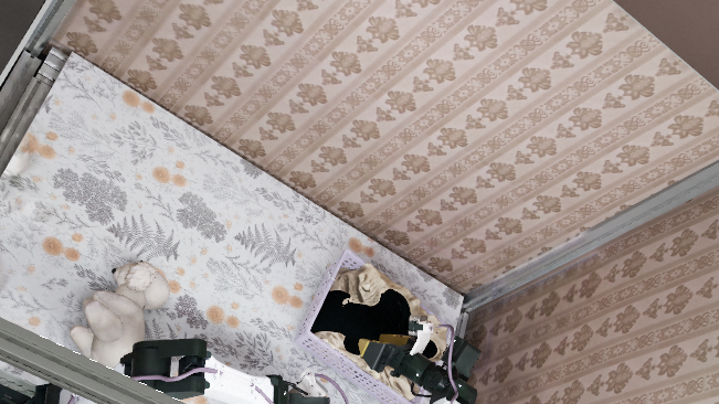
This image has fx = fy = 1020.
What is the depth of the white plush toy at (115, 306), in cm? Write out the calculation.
Physical span ≈ 12.0 cm
Opposite edges: (98, 291), (144, 334)
Apparent span = √((144 - 98)² + (334 - 291)²) = 63 px
Distance = focal length · physical span / apparent span = 1020 · 12.0 / 63 = 194.3 cm
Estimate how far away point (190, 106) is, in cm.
226.9
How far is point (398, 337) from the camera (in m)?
2.120
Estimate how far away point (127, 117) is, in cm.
220.2
